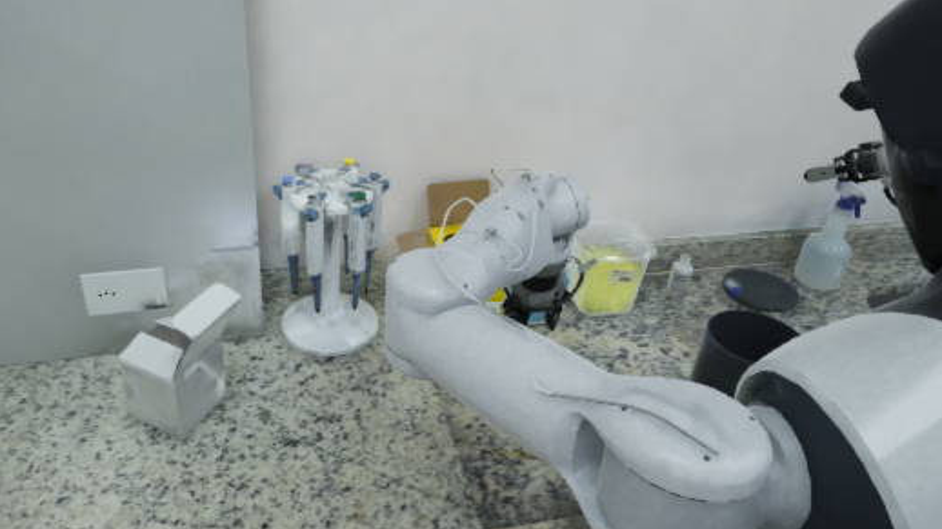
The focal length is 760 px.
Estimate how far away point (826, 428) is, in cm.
54.3
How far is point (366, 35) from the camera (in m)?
1.180
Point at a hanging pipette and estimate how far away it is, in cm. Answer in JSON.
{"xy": [291, 251], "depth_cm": 119.7}
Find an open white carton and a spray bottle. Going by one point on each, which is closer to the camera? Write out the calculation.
Open white carton: pixel (204, 384), depth ≈ 108.4 cm
Spray bottle: pixel (817, 262), depth ≈ 147.8 cm
Compare the depths: 108.4 < 147.8
Answer: open white carton
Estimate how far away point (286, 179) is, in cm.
114.4
